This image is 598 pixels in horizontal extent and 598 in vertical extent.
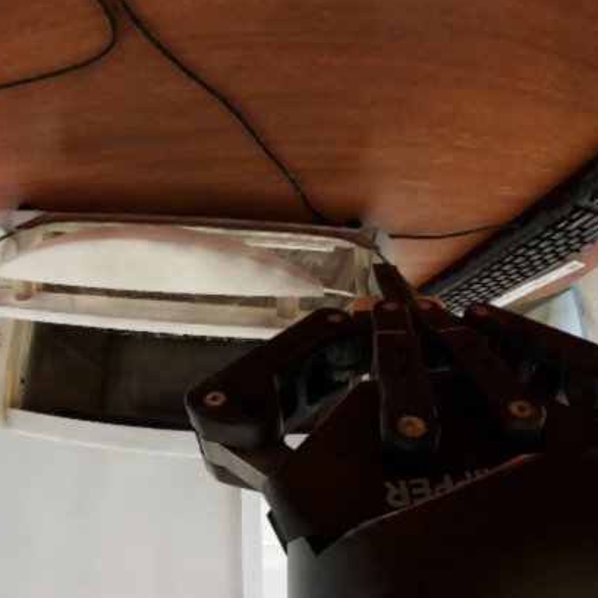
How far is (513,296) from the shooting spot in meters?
0.530

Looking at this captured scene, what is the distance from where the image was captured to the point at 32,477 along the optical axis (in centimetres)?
144.6

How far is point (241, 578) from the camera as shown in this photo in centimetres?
146.8

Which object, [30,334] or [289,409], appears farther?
[30,334]

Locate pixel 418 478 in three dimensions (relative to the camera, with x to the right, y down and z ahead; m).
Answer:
(0.023, 0.035, 0.069)

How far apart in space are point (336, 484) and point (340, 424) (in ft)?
0.055

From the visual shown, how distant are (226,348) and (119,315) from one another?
341mm

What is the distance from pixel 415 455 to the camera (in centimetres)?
7.0

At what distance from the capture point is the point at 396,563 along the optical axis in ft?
0.126

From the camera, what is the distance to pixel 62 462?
59.28 inches

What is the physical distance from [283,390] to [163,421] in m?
0.271

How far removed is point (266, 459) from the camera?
3.29 inches

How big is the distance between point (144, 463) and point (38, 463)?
0.533 meters

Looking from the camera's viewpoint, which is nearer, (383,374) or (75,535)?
(383,374)

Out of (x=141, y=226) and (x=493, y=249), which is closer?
(x=141, y=226)

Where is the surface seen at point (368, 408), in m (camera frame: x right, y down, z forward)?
(0.016, 0.025, 0.089)

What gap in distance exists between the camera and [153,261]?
14.0 centimetres
